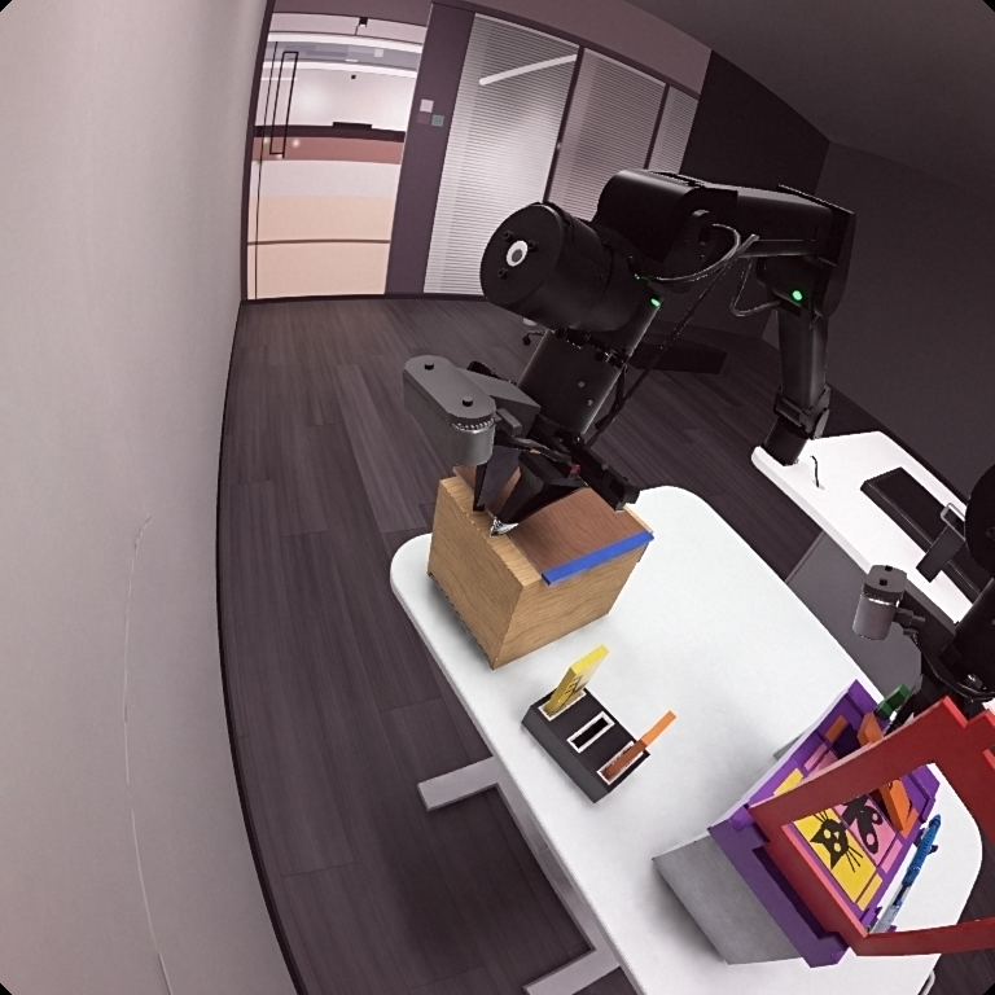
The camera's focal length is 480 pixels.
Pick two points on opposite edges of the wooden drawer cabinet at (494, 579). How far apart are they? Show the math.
True size ≈ 17.7 cm
Opposite edges: (429, 557), (601, 617)
Apparent size = √((601 - 429)² + (617 - 557)²) = 182 px
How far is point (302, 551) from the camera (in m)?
1.293
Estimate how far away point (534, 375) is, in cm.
29.9
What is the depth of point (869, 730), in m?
0.233
